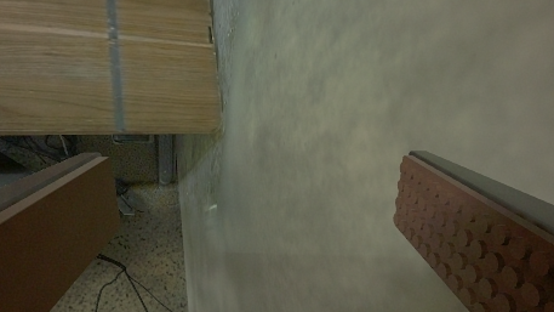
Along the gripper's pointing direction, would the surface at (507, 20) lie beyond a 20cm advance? No
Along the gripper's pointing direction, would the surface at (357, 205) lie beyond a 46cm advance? No
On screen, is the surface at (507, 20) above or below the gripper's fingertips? Above
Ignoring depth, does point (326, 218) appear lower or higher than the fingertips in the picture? Lower
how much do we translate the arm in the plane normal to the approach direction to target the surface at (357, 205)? Right: 10.5cm / down: 10.8cm
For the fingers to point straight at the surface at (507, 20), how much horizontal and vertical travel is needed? Right: 15.7cm / up: 6.0cm
